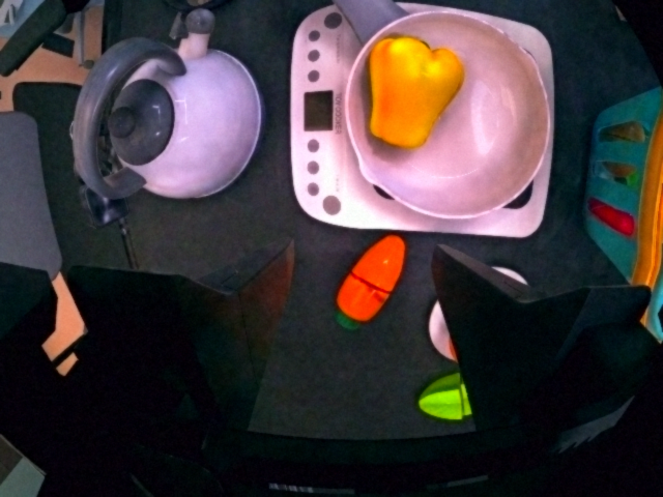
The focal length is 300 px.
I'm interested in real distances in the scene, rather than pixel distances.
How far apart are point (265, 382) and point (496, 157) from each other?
0.310 m

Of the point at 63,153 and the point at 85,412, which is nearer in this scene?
the point at 85,412

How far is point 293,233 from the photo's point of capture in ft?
0.783

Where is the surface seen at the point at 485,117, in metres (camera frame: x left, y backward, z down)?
(-0.097, -0.156, -0.082)

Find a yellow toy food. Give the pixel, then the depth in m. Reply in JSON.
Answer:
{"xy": [411, 80], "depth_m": 0.116}

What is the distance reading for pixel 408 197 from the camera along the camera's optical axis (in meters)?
0.168

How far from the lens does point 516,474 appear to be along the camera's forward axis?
1.6 centimetres

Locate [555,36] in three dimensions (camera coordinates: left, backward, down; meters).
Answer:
(-0.185, -0.149, -0.175)

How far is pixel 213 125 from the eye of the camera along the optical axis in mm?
163

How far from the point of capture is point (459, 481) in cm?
36.0

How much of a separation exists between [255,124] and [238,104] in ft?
0.081

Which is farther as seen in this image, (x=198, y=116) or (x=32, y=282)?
(x=198, y=116)

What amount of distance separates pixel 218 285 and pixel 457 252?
0.262 ft

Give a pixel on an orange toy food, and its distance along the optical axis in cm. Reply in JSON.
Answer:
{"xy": [384, 276], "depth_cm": 20.7}

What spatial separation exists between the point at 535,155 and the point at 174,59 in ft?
0.703

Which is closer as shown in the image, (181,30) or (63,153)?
(181,30)

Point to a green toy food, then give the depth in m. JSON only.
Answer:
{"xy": [437, 393], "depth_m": 0.249}

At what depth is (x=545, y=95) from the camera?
12.0 cm

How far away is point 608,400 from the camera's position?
0.096ft

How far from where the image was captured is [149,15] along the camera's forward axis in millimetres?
180

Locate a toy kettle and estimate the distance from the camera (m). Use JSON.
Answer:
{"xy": [222, 95], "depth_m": 0.160}
